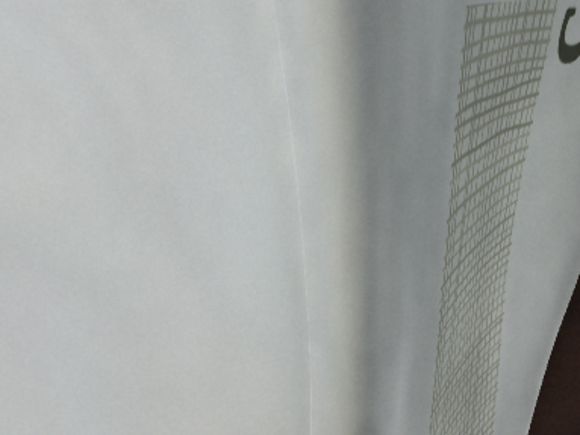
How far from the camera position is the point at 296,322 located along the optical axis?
5.04 inches

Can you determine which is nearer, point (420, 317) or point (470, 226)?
point (420, 317)

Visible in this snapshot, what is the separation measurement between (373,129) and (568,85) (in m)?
0.15

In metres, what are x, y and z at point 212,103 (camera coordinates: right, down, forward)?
(-0.016, -0.024, 0.125)

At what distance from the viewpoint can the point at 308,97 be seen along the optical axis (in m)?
0.09

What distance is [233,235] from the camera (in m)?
0.13

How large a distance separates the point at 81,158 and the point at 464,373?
0.15 metres

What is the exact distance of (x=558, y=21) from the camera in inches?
7.41

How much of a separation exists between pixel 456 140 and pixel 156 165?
76mm

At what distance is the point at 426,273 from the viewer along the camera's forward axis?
14.3 cm

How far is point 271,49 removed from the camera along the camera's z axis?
0.10 m

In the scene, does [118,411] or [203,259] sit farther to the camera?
[118,411]

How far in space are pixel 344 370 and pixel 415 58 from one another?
59mm

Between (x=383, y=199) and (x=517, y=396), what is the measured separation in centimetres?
20.7

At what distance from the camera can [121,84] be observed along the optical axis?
15.0 cm

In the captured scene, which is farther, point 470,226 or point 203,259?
point 470,226

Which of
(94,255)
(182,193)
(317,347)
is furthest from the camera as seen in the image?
(94,255)

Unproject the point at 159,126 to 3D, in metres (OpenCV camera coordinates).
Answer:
(-0.031, -0.022, 0.142)

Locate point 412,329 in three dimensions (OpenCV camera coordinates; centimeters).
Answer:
(3.0, 2.7, 13.8)

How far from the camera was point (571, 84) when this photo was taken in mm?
211

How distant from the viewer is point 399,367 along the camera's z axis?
129 mm

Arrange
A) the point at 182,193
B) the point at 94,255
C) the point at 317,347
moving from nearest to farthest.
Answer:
the point at 317,347, the point at 182,193, the point at 94,255

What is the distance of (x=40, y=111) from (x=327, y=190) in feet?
0.36
